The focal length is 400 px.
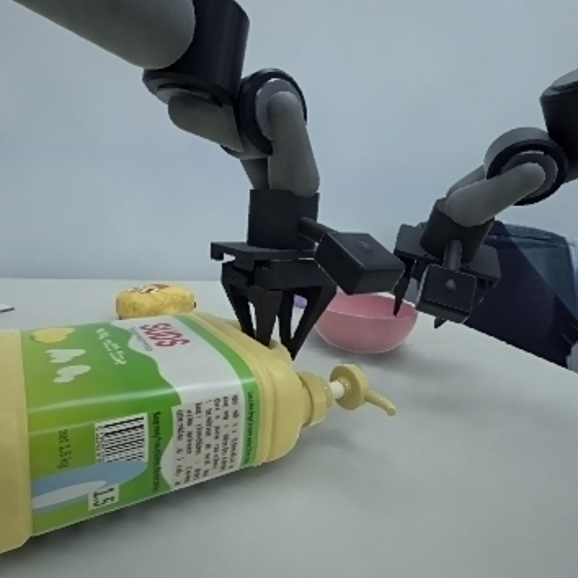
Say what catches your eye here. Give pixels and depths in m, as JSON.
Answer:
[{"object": "yellow bottle", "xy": [100, 387], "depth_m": 0.192}]

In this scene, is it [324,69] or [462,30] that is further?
[462,30]

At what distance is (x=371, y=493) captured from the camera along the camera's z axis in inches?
9.74

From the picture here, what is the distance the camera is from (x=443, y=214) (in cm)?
39.8

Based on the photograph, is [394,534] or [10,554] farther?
[394,534]

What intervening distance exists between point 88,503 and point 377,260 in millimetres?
200

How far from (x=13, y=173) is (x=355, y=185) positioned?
67.4 cm

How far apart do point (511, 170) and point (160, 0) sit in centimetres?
30.0

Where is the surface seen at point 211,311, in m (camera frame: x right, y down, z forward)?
(-0.122, 0.032, 0.600)

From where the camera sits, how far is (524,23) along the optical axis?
0.921 metres

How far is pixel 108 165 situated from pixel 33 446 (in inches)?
26.35

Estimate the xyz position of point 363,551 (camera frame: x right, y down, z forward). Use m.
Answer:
(0.035, 0.130, 0.206)

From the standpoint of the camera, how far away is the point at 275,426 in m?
0.239

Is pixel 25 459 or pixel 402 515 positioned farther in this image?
pixel 402 515

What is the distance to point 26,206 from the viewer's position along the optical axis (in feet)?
2.244

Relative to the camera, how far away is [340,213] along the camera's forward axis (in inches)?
34.76

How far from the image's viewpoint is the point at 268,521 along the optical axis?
0.709 feet

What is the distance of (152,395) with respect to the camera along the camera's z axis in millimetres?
198
